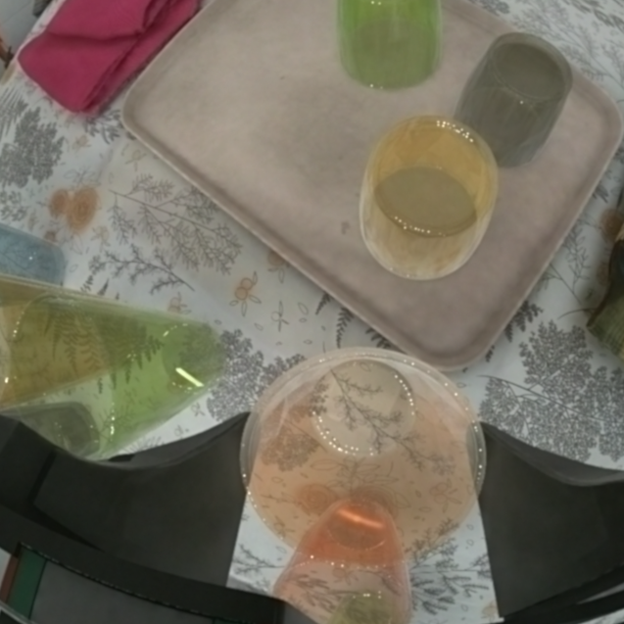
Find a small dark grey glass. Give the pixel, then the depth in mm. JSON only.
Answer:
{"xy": [528, 96], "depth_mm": 158}

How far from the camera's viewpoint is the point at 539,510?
72 mm

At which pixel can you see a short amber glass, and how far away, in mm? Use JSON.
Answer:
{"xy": [430, 167], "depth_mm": 162}

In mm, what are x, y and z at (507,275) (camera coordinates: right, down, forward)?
(134, -24, 235)

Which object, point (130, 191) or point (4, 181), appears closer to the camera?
point (130, 191)

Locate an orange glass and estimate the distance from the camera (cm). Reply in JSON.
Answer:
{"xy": [384, 471], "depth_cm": 18.4}

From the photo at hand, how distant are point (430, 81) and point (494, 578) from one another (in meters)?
0.310

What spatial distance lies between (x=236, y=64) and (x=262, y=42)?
30 mm

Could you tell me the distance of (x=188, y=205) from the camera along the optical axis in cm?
29.0

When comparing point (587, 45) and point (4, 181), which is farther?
point (4, 181)

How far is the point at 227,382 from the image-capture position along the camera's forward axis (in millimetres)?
281

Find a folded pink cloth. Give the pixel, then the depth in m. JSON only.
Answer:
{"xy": [88, 69], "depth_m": 0.297}

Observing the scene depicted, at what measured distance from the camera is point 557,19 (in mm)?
221

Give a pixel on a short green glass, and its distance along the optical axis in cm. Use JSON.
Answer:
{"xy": [403, 24], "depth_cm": 18.4}

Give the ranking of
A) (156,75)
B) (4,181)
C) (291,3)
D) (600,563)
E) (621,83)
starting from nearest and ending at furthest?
(600,563), (621,83), (291,3), (156,75), (4,181)

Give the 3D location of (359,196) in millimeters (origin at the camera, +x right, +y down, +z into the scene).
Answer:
(32, -81, 258)

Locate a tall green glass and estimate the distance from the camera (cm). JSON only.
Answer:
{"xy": [97, 384], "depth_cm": 22.1}

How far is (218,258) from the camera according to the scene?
0.283 meters

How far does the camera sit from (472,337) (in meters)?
0.241

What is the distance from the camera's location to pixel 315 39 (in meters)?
0.266

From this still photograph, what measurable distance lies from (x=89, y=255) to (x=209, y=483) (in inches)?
11.63

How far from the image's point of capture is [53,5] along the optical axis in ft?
1.196

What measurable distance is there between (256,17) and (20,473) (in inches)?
14.99
